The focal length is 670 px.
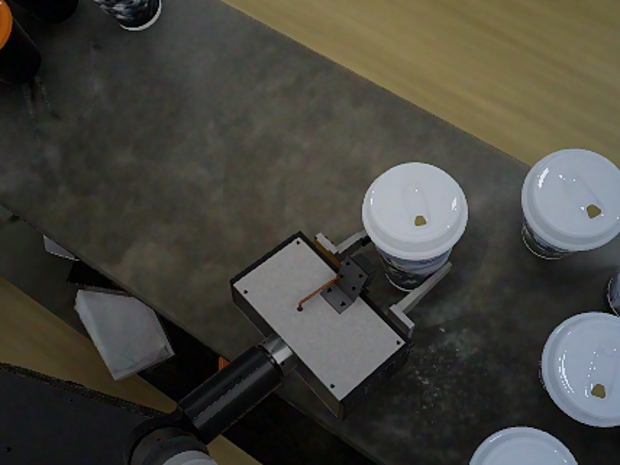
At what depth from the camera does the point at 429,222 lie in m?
0.556

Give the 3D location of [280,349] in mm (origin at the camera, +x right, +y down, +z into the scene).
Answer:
(-25, 100, 575)

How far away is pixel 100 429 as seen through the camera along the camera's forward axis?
4.669 feet

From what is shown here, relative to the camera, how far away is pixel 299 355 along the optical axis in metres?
0.568

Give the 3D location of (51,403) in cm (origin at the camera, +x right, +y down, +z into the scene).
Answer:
(-54.1, 35.9, 145.5)

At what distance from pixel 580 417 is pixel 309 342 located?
22.9 centimetres

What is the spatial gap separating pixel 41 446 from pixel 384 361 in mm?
1120

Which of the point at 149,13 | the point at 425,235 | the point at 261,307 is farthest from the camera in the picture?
the point at 149,13

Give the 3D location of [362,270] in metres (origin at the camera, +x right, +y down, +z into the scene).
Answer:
(0.046, 0.032, 0.575)

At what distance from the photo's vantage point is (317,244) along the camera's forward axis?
0.632 metres

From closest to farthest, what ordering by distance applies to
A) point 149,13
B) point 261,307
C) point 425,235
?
point 425,235, point 261,307, point 149,13

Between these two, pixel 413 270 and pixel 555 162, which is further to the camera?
pixel 413 270

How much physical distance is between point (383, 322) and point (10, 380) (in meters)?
1.163

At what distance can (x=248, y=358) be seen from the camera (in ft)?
1.865

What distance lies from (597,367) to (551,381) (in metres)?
0.038

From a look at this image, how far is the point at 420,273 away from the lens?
0.617m

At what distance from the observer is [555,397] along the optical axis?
1.765 ft

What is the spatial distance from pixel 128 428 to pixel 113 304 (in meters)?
0.428

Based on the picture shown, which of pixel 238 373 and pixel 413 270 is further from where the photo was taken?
pixel 413 270

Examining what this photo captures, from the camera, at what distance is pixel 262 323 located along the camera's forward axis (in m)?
0.600

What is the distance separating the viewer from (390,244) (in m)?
0.563

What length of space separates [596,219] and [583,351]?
11.1 cm
